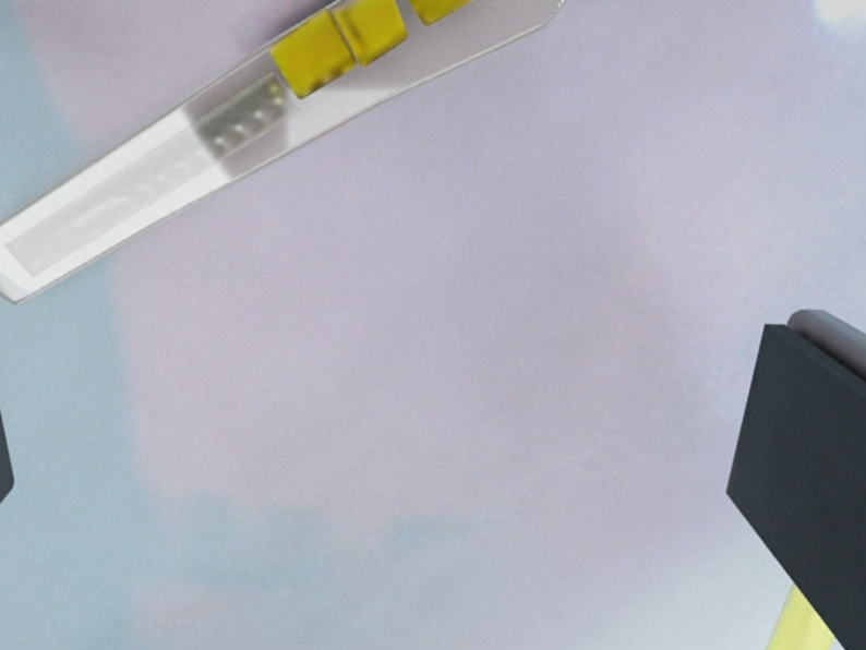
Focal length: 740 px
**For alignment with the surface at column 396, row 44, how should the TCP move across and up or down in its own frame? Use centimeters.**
0.4 cm to the right, 3.5 cm up

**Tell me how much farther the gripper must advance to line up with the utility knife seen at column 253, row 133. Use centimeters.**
~8.3 cm

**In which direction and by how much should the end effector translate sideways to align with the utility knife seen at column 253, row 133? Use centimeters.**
2.4 cm to the left

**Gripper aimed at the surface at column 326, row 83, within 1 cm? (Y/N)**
N

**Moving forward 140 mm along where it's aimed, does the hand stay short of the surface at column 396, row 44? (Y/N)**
N

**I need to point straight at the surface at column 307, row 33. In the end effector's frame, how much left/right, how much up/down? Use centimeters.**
1.3 cm to the left, 3.6 cm up

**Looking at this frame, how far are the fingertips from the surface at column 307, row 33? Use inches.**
~3.6 in

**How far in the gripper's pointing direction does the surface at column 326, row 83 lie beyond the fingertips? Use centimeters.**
~8.2 cm

